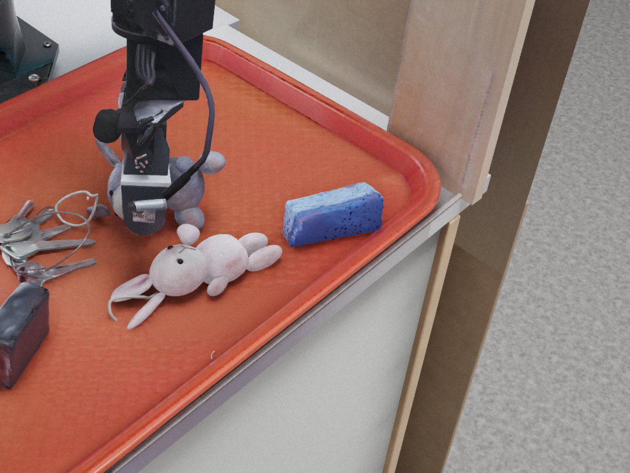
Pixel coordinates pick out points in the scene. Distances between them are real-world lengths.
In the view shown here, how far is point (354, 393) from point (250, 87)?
267mm

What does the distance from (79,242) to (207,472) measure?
180 mm

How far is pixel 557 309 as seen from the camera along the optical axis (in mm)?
1684

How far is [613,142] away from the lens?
2.075 m

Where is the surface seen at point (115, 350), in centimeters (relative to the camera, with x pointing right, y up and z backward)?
(-12.0, -6.9, -57.3)

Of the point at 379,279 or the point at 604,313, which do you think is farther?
the point at 604,313

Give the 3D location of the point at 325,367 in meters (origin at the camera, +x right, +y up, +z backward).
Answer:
(0.008, -0.098, -0.710)

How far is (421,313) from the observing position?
79.8cm

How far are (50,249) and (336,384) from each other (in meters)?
0.249

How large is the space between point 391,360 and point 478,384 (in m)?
0.773

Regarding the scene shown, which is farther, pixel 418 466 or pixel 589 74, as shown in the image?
pixel 589 74

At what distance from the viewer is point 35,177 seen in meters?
0.683

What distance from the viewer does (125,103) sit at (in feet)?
1.833

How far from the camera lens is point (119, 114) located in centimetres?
55.7

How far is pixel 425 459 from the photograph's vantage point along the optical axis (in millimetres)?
1016

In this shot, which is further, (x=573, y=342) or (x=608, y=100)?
(x=608, y=100)

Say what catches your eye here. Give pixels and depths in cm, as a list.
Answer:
- blue sponge (309, 213): 63.7 cm
- pink plush rabbit (184, 278): 59.0 cm

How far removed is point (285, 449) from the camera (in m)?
0.737
